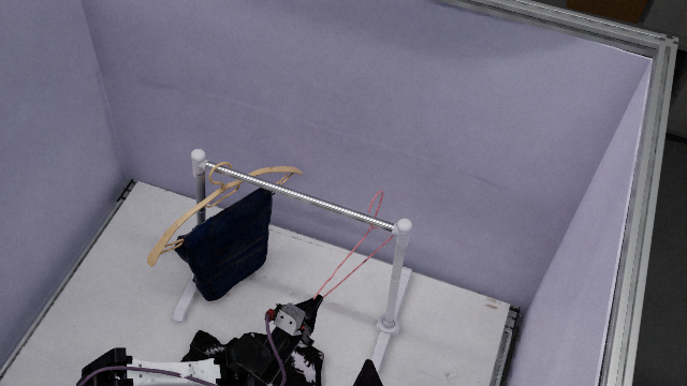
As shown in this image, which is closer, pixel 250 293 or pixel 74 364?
pixel 74 364

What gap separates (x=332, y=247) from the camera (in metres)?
2.094

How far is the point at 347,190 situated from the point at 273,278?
317 mm

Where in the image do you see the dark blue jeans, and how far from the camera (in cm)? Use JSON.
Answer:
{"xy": [225, 234], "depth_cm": 181.1}

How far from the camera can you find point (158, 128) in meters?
2.001

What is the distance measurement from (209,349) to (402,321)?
1.626 feet

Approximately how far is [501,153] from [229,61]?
2.149ft

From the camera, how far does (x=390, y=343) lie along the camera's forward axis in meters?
1.923

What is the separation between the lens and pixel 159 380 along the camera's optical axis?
55.54 inches

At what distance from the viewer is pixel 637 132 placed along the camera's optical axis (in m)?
1.213

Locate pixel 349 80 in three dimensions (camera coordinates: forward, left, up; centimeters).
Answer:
(165.5, -1.3, 24.6)

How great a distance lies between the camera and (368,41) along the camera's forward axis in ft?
5.088

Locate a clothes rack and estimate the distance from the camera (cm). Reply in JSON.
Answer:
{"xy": [392, 327], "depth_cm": 192.4}

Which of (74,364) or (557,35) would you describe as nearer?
(557,35)

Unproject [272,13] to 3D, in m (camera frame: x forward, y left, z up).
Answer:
(1.587, 0.150, 0.378)

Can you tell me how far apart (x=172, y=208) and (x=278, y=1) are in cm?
81.9

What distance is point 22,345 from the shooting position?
1.888 metres

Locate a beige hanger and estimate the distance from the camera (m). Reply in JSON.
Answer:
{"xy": [167, 236], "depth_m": 1.709}

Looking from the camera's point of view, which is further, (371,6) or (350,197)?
(350,197)

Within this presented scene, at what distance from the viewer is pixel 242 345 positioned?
56.13 inches
